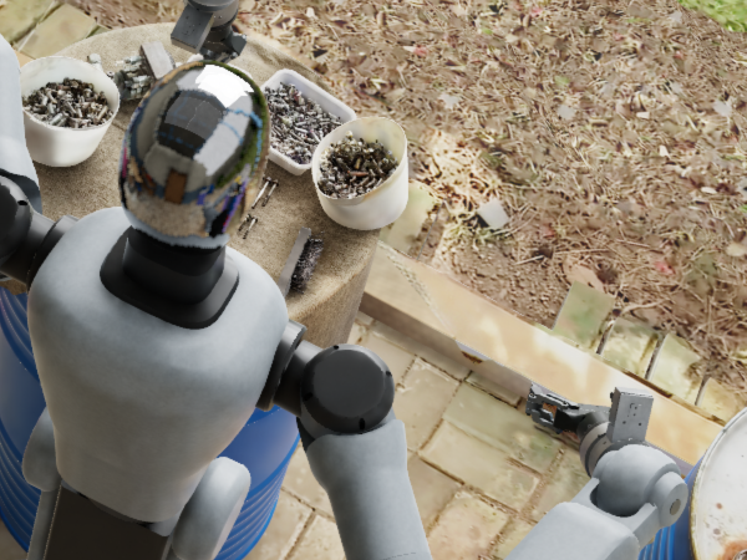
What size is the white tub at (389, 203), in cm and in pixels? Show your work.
Real size ≈ 16.9 cm
Edge pixels: (359, 118), (359, 228)
Size in pixels = 228 - 118 = 110 px
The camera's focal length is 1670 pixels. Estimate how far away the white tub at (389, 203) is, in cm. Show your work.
Depth = focal length * real size / size in pixels = 1670 * 16.9 / 110 = 256.6 cm
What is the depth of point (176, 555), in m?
2.124
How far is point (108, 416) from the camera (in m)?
1.799
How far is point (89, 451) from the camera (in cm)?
189.7
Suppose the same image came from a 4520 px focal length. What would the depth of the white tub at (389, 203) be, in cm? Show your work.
Depth = focal length * real size / size in pixels = 4520 * 16.9 / 110 = 694.4 cm
